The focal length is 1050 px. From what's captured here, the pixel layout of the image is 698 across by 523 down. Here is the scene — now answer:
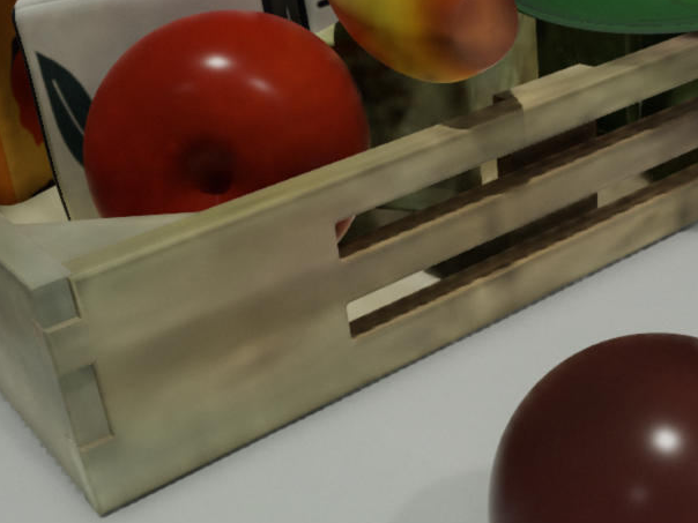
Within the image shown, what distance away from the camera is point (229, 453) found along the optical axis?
0.23 m

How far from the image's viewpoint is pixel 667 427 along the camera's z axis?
13.5 centimetres

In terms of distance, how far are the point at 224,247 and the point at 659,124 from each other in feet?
0.44

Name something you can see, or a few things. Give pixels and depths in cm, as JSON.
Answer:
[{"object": "wooden tray", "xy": [284, 309], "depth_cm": 22.5}, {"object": "yellow banana", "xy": [430, 5], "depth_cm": 22.9}]

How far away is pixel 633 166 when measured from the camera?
0.28 metres

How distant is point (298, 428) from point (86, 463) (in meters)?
0.05

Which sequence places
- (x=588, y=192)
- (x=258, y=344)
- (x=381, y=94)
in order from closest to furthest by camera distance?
(x=258, y=344), (x=588, y=192), (x=381, y=94)

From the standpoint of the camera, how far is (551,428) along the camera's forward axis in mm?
144

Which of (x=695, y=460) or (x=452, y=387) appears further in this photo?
(x=452, y=387)

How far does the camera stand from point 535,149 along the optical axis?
0.27m

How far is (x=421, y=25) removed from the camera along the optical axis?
9.11 inches

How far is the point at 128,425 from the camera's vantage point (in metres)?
0.21

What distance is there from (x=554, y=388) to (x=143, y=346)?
0.299 feet

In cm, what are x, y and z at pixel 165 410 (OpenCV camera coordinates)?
(-3.8, 3.1, 21.5)

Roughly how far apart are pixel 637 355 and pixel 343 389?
10.6 centimetres

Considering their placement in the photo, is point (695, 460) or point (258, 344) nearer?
point (695, 460)

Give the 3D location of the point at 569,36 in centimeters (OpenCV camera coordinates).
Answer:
(7.6, -7.8, 36.3)

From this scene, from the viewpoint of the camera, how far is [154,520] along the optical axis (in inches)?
8.33
